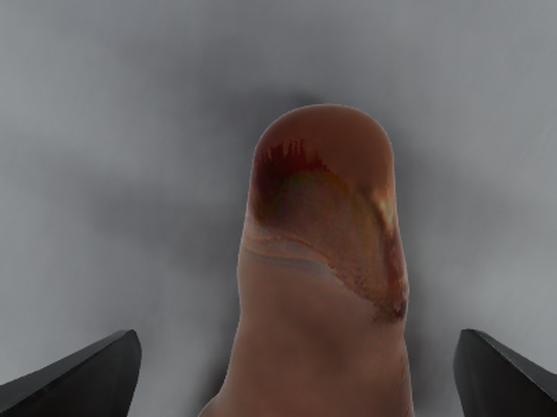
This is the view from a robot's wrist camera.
How far is the spot at pixel (528, 270) away from the spot at pixel (366, 100)? (in cm) Answer: 7.8
Need depth of the spot at pixel (366, 100) from the camera. (in cm) Answer: 15.9
closest to cam between the spot at pixel (343, 195) and the spot at pixel (32, 250)? Answer: spot at pixel (343, 195)
What's the depth of the spot at pixel (528, 270) in this frame? (in cm) Answer: 16.1
Measure how far the spot at pixel (14, 302) and the spot at pixel (171, 150) are from each other. (in cm) Answer: 7.6
